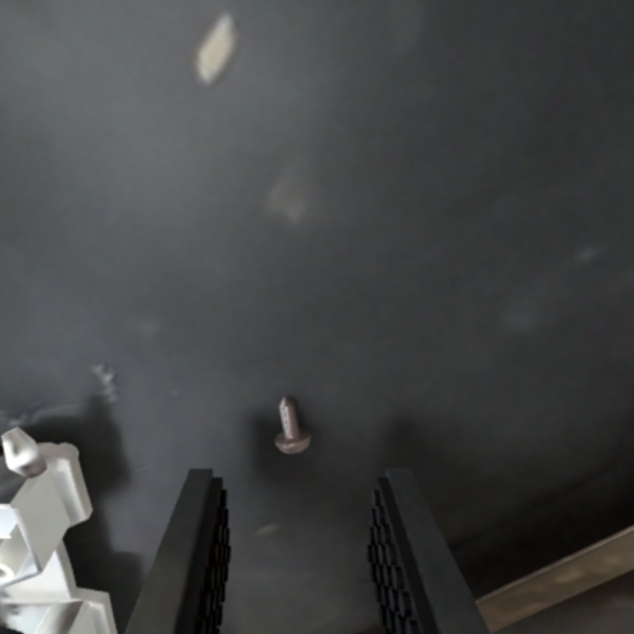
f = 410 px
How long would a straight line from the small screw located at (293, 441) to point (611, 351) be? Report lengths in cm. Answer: around 8.0 centimetres
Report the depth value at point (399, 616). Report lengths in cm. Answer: around 6.1 centimetres
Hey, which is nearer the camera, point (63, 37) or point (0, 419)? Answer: point (63, 37)
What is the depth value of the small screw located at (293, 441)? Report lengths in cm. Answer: around 9.9 centimetres
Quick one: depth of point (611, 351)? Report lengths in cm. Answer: around 10.5 centimetres
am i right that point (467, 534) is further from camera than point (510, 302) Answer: yes
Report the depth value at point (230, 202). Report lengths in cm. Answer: around 8.3 centimetres
